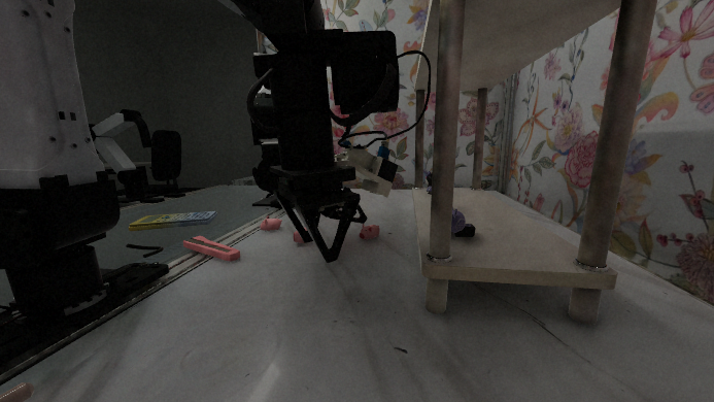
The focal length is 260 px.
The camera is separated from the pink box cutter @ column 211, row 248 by 0.473 m.
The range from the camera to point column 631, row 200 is 0.454 m.
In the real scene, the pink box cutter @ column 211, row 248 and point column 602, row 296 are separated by 0.592 m, point to point.
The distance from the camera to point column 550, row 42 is 0.340 m.
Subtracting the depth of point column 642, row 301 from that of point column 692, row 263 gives 0.051 m.
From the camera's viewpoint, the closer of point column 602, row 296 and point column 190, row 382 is point column 190, row 382.
